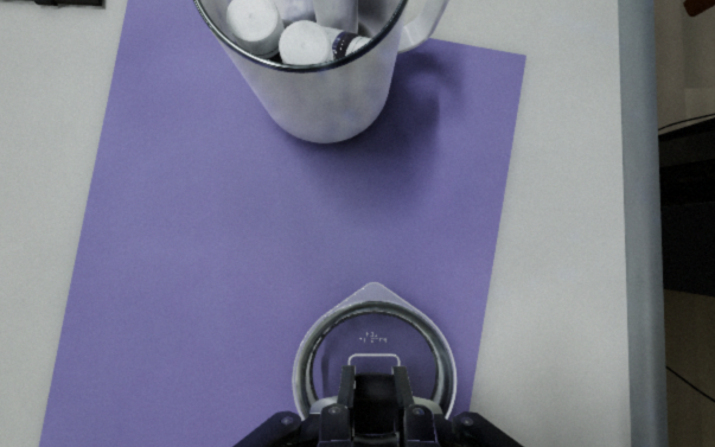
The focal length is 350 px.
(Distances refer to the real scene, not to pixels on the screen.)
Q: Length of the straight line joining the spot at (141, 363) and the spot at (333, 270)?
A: about 133 mm
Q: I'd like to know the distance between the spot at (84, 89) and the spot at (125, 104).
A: about 30 mm
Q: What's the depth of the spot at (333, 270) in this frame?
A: about 223 mm
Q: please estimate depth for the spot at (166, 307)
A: about 222 mm
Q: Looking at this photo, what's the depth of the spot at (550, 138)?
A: about 231 mm
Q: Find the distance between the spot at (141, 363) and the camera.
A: about 221 mm
